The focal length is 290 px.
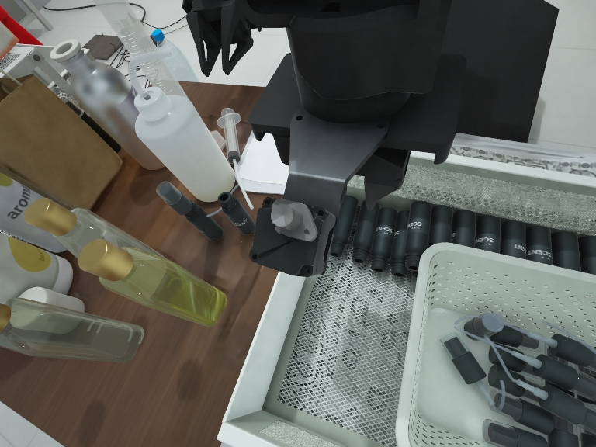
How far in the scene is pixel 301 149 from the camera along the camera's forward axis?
0.13 metres

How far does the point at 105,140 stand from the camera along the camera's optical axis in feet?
1.73

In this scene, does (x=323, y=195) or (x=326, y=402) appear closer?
(x=323, y=195)

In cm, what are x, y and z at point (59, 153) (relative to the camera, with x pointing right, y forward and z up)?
(-35.2, 43.2, 10.4)

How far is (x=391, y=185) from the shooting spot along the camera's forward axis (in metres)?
0.16

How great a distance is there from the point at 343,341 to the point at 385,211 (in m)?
0.16

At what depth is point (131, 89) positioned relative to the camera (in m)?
0.41

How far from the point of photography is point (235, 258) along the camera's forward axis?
397mm

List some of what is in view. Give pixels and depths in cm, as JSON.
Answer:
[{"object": "small black bottle", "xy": [243, 220], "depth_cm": 37.6}, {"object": "black perfume bottle", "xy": [383, 241], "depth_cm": 34.0}, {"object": "white squeeze bottle", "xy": [195, 146], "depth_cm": 35.7}]

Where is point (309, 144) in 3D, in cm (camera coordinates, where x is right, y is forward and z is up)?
(0.5, 13.5, 3.6)

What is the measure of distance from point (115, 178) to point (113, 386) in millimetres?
339

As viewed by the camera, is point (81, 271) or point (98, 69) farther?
point (81, 271)

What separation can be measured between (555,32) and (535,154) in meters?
1.03

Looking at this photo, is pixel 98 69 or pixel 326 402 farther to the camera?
pixel 98 69

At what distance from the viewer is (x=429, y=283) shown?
277mm

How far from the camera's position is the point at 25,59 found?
1.452 feet

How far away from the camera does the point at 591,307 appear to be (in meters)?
0.25

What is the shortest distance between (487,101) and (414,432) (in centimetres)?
66.6
